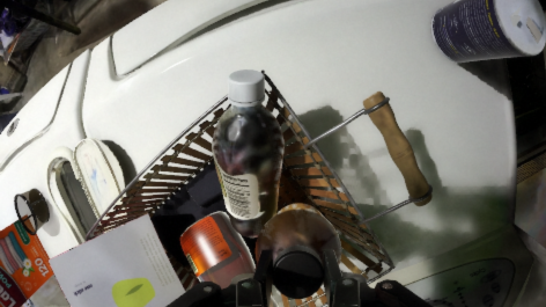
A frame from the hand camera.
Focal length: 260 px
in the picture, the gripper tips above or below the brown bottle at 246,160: below
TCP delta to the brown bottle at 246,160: 0.04 m to the left, then 0.06 m up, then 0.06 m forward
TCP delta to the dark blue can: 0.19 m to the right, then 0.19 m up, then 0.07 m forward
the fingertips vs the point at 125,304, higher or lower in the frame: higher
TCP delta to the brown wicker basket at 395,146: 0.08 m to the right, then 0.07 m up, then 0.05 m forward
